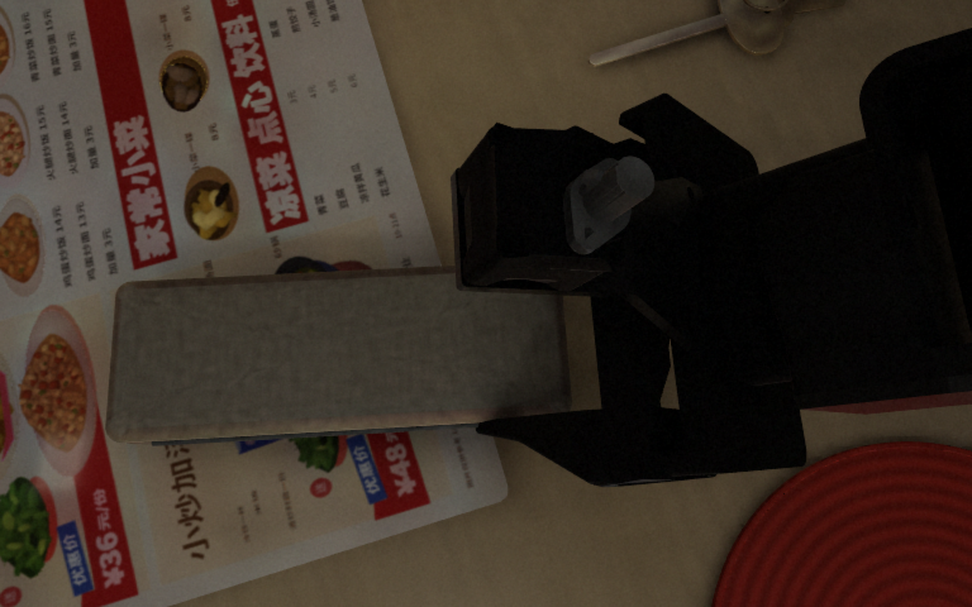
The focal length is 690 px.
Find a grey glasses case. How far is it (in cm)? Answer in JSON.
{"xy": [485, 361], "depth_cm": 24.5}
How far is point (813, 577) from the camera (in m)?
0.272
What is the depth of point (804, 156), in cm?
32.1
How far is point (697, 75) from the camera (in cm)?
33.1
